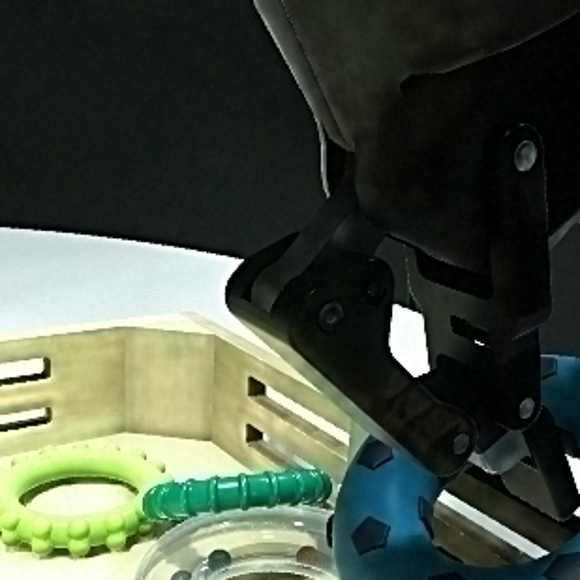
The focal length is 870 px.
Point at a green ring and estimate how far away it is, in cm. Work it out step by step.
Pixel: (235, 492)
Opposite edges: (142, 504), (331, 483)
Span in the image = sqrt((331 - 142)^2 + (504 - 483)^2) = 190 px
Real span: about 6.1 cm
Depth = focal length * real span / span in the image = 870 * 6.1 / 190 = 27.9 cm
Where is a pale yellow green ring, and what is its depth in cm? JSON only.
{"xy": [111, 532], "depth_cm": 28.7}
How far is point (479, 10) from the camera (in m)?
0.13
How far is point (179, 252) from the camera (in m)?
0.76
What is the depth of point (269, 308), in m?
0.16
